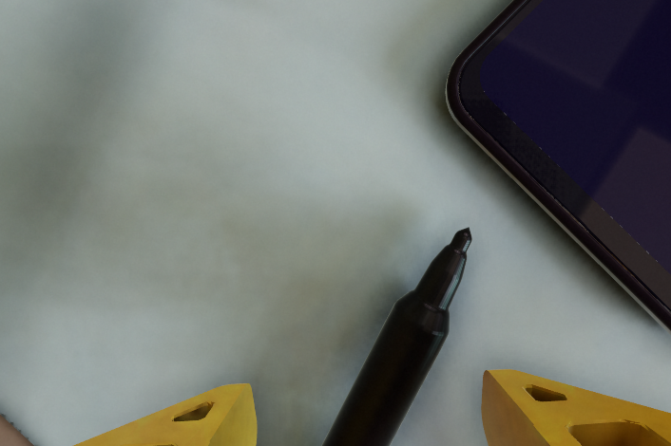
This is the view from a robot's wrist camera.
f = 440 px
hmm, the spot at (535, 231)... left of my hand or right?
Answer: right
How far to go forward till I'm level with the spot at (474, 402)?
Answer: roughly 0.7 cm
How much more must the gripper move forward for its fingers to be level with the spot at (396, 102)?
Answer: roughly 3.0 cm
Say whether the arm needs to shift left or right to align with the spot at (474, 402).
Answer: right
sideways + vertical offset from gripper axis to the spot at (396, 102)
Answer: right: 0.8 cm, up: 5.3 cm
